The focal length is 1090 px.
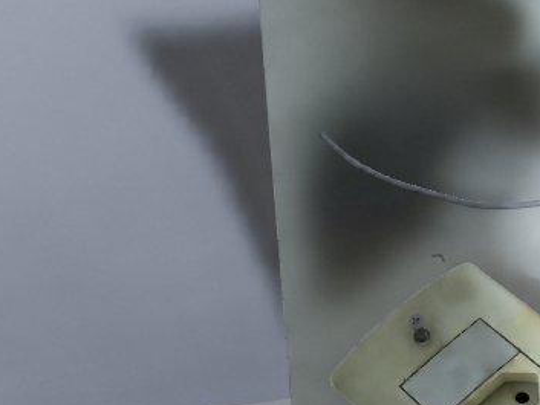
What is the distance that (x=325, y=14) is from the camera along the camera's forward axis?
2.147 feet

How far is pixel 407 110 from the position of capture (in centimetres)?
59.3

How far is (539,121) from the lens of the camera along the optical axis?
0.566 meters

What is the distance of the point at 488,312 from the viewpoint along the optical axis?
1.476ft

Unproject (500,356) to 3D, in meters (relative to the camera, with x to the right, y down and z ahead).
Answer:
(0.086, 0.059, 0.436)

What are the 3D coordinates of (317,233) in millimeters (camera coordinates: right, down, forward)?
(23, 15, 561)

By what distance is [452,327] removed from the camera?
449 millimetres

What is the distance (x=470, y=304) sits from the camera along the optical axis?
1.489ft

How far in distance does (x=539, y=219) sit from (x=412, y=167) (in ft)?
0.227

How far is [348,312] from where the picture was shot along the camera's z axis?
52.9 cm

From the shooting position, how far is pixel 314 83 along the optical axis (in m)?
0.623

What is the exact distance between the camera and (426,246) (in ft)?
1.770

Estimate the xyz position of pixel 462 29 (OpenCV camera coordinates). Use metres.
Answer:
(0.104, -0.095, 0.617)
